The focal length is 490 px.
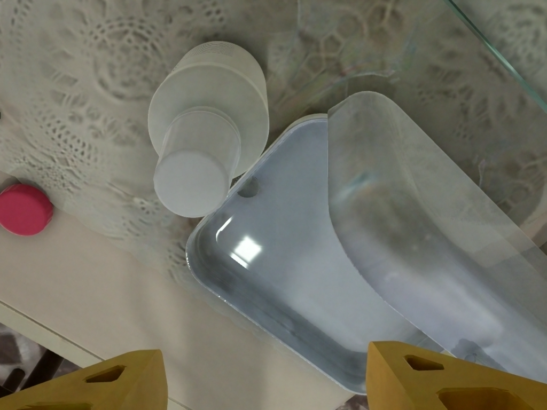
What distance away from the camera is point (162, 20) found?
0.23 metres

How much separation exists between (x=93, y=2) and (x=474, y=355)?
211 millimetres

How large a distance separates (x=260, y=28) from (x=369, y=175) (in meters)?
0.12

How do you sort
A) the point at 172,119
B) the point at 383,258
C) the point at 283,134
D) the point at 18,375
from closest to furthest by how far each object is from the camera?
the point at 383,258
the point at 172,119
the point at 283,134
the point at 18,375

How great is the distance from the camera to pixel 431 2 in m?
0.23

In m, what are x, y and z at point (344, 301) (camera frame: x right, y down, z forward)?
(0.043, 0.059, 0.298)

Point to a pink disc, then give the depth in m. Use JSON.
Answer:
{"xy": [29, 206], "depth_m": 0.258}

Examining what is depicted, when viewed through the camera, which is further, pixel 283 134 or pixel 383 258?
pixel 283 134

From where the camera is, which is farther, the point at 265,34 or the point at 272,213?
the point at 272,213

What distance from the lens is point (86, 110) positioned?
245mm

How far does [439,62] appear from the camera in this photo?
240 mm

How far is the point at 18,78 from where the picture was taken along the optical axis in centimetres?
23.7

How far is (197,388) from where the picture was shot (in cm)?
32.9

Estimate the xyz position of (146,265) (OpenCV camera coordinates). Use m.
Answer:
(-0.074, 0.035, 0.285)

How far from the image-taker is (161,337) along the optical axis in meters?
0.31

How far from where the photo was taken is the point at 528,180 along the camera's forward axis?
26.9 centimetres

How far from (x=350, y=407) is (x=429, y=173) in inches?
49.27

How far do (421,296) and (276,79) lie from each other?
0.15 meters
